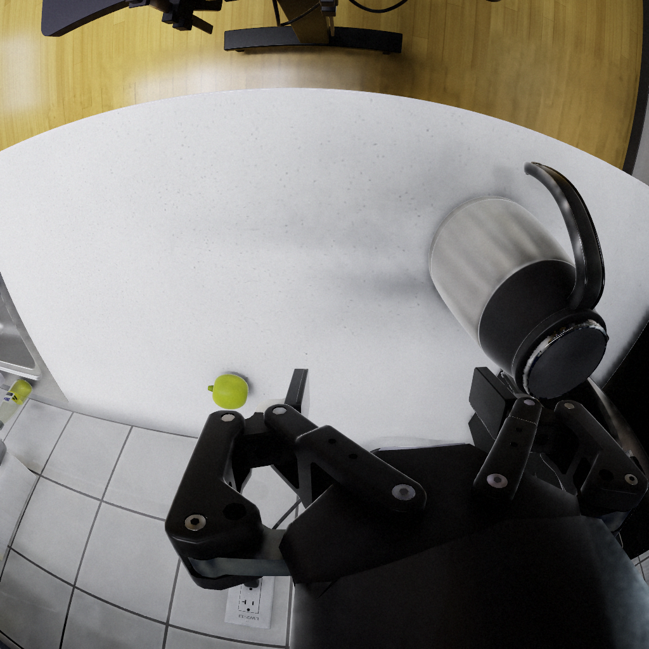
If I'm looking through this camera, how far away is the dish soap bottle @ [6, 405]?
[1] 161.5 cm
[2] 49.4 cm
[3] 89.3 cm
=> [2]
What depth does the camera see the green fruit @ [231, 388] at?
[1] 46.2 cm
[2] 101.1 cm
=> [1]
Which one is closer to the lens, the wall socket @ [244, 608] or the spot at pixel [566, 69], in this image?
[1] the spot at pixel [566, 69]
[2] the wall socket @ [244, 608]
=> [2]
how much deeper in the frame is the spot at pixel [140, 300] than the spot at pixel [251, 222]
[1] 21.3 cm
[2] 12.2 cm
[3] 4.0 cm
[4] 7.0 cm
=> [4]
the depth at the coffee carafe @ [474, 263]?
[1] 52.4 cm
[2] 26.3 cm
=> [2]
